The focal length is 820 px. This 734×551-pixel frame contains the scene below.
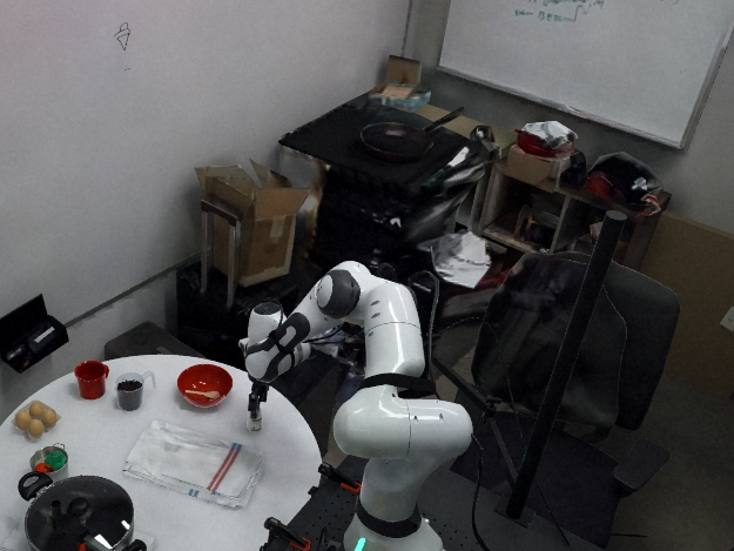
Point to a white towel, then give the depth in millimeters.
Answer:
[196,459], 2143 millimeters

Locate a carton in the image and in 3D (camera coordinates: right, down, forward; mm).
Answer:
(254, 254), at (-413, -77, 2963)

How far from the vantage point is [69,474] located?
205.2 cm

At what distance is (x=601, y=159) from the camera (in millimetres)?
3504

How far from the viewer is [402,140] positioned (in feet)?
11.267

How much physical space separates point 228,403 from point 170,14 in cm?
127.4

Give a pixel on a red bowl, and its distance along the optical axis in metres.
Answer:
[217, 378], 2.399 metres

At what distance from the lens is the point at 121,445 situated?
2.158m

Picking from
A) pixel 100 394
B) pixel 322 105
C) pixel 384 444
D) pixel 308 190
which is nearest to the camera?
pixel 384 444

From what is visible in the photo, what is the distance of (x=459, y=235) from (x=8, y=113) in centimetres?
205.2

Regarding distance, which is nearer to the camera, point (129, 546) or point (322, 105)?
point (129, 546)

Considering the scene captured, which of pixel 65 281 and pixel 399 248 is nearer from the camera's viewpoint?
pixel 65 281

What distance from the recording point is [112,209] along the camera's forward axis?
2751 mm

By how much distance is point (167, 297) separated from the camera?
3.228 meters

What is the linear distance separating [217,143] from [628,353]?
5.356ft

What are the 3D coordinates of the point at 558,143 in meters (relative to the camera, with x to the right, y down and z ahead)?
(0.774, -0.536, 3.438)

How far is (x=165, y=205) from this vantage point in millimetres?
2971

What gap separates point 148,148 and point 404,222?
0.997 meters

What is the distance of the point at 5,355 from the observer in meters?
2.595

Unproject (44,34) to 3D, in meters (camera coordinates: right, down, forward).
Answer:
(-0.915, -0.684, 2.246)
